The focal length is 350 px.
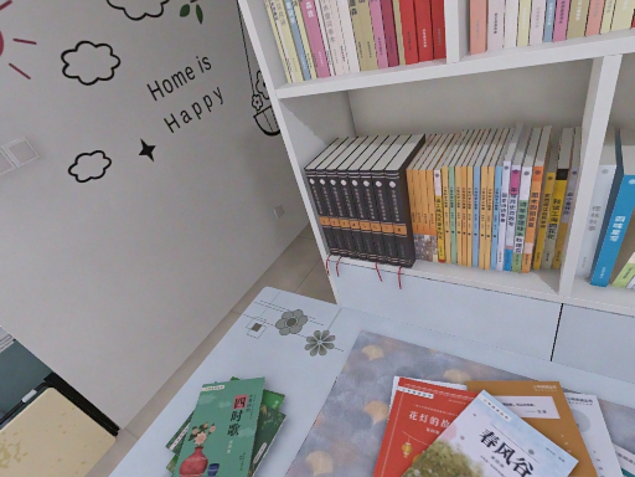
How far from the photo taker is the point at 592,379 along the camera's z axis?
2.219 feet

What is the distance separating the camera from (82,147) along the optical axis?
143.7 cm

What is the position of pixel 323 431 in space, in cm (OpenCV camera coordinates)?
(1.2, 40.5, 72.8)

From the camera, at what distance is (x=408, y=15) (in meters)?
0.502

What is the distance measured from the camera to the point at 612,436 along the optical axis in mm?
595

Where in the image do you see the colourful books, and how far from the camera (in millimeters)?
(466, 199), 645 millimeters

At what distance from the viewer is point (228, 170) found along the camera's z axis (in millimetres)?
2091

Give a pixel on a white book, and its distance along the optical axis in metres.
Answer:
(599, 449), 0.575 metres

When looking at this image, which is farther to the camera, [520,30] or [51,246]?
[51,246]

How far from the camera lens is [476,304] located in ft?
2.403

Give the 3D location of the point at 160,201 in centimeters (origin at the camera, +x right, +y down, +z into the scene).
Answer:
(-79.3, -18.5, 175.2)

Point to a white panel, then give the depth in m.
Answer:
[430,308], 0.813 m

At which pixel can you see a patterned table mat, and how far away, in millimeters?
(375, 365), 819 millimeters

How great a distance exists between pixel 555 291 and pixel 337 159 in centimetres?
48.5

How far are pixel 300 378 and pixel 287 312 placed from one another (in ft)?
0.761

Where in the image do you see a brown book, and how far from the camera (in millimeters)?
[523,398], 663 millimeters

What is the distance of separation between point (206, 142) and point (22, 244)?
0.971 metres

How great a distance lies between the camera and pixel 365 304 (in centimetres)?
93.8

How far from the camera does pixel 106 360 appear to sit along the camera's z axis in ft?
5.323

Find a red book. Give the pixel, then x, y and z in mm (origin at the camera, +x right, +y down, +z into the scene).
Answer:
(424, 415), at (212, 350, 686)

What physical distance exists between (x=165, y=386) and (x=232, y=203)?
43.18 inches

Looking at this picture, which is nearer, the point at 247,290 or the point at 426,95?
the point at 426,95

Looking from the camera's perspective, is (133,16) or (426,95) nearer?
(426,95)
